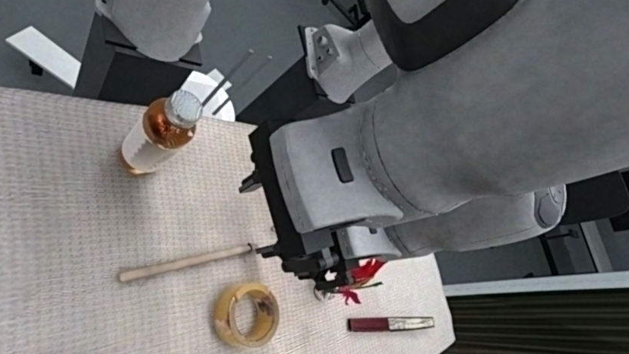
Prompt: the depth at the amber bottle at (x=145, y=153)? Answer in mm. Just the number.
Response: 423

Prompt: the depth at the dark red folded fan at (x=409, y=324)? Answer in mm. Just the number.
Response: 794

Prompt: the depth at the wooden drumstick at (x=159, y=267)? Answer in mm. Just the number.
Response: 459

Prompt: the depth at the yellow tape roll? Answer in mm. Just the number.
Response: 507

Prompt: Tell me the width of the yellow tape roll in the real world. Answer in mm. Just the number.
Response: 107

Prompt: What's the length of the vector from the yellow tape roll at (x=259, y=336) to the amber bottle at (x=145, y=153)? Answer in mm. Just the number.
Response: 324

